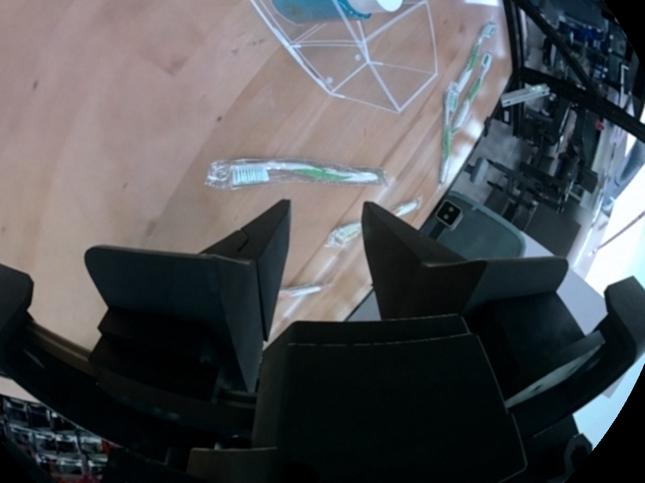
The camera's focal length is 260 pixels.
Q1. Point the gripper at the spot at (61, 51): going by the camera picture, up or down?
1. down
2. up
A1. 2

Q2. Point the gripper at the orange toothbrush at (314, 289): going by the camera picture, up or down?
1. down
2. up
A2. 1

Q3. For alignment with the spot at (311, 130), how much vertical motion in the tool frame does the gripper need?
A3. Up: 7 mm

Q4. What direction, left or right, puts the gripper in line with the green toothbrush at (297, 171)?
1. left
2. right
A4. 1

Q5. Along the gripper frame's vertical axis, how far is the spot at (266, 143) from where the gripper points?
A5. Up: 1 mm

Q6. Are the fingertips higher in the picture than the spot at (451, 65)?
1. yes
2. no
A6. 2

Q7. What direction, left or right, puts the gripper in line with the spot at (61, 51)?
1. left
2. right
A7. 1

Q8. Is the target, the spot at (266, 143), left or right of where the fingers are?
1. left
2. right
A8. 1

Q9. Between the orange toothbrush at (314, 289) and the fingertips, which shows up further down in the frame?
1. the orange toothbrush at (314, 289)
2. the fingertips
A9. 1

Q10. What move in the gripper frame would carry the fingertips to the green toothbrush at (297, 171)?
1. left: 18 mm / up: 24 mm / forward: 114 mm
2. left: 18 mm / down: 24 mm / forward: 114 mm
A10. 2

